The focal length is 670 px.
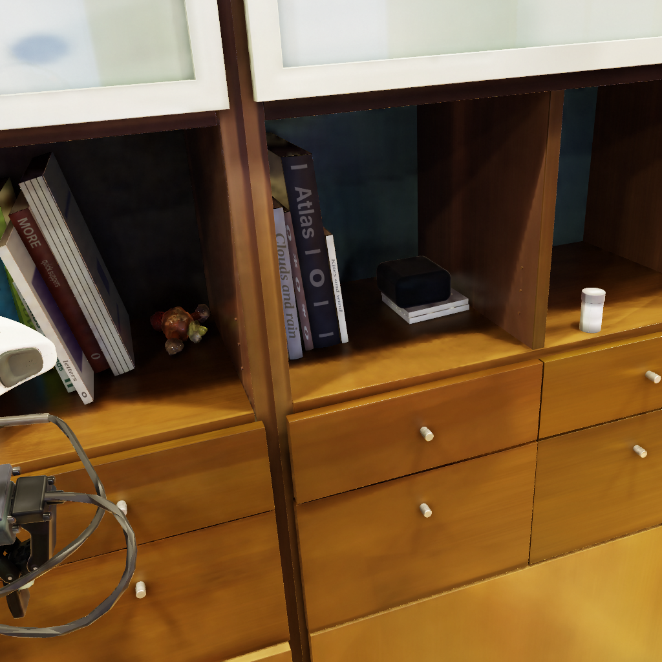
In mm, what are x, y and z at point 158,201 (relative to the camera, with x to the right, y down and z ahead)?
(-262, -196, 1013)

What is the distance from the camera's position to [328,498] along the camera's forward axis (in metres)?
0.85

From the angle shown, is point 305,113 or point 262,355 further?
point 262,355

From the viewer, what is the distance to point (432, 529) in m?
0.93

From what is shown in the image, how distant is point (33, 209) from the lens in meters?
0.78

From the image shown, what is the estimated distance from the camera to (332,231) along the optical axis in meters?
1.12

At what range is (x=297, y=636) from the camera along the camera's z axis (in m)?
0.95

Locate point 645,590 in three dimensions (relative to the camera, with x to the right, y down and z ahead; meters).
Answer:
(0.535, 0.442, 1.137)

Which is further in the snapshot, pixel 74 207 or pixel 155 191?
pixel 155 191

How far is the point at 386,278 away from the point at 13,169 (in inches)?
21.78

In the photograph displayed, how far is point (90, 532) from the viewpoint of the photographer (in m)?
0.37

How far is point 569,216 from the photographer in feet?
4.12

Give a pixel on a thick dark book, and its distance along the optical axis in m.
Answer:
(291, 177), 0.825 m

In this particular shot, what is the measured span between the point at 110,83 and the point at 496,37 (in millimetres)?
389

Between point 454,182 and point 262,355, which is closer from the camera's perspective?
point 262,355

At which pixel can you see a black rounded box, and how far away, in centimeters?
(433,278), 98.3 centimeters

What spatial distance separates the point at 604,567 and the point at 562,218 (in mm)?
619

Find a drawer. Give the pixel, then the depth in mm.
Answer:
[221, 458], 777 mm

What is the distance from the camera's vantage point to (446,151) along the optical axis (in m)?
1.01

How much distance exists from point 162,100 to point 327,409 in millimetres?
391
